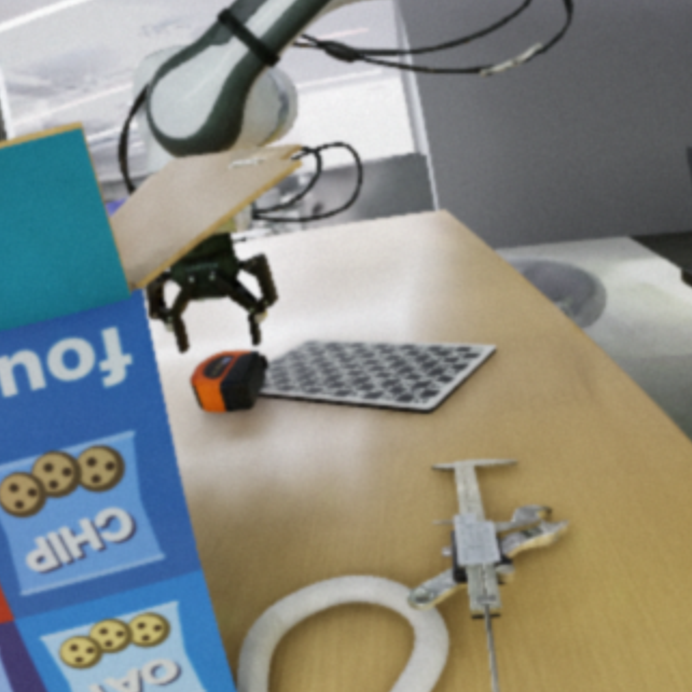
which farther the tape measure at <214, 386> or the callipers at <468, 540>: The tape measure.
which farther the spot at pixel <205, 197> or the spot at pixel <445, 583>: The spot at pixel <445, 583>.
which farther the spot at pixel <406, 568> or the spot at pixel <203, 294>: The spot at pixel <203, 294>.
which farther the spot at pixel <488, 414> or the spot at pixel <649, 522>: The spot at pixel <488, 414>.
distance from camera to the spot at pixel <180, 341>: 73.4 cm.
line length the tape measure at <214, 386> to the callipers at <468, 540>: 41.4 cm.
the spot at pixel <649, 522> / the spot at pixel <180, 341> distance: 54.0 cm.
